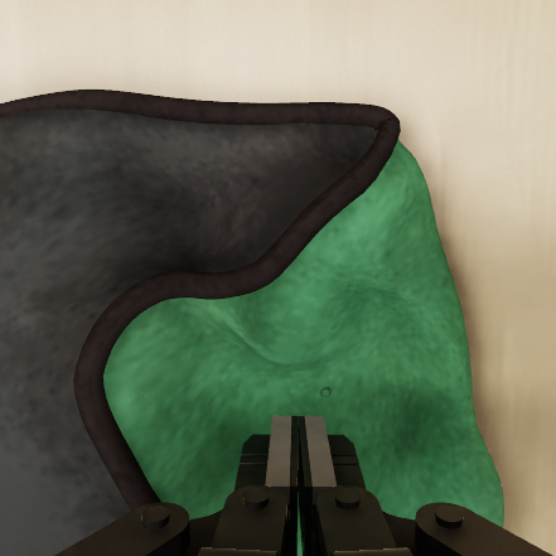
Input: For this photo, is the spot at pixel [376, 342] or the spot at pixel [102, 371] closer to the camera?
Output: the spot at pixel [102, 371]
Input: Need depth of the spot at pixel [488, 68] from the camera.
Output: roughly 179 mm
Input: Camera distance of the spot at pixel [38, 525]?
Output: roughly 169 mm
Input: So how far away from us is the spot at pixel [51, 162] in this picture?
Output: roughly 170 mm
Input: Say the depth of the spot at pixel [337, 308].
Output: roughly 174 mm
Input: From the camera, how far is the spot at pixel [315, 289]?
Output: roughly 167 mm
